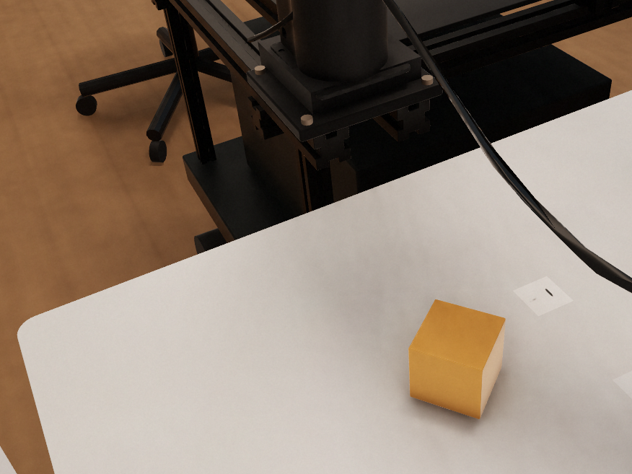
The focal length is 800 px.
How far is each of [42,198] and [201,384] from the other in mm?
1616

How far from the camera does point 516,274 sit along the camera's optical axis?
509 millimetres

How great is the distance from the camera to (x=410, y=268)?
52.3cm

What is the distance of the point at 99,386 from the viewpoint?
1.544ft

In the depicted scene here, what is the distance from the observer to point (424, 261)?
1.728 ft

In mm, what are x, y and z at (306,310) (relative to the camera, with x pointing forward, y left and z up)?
(502, 6, -46)

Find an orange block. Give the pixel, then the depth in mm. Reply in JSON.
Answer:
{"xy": [459, 374], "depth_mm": 410}

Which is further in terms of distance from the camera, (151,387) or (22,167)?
(22,167)

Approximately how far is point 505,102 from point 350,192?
0.817 feet

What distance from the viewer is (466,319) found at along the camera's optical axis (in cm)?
42.8

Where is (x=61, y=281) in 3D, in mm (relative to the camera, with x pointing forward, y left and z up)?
(1708, 544, -94)

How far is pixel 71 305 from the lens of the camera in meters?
0.527

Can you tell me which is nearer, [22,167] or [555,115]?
[555,115]

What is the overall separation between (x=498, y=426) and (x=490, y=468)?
0.087ft

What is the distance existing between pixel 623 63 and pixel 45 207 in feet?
5.128

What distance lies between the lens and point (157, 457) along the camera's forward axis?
16.85 inches

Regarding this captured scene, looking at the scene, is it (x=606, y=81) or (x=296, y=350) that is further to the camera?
(x=606, y=81)

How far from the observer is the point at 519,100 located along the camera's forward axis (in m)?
1.084
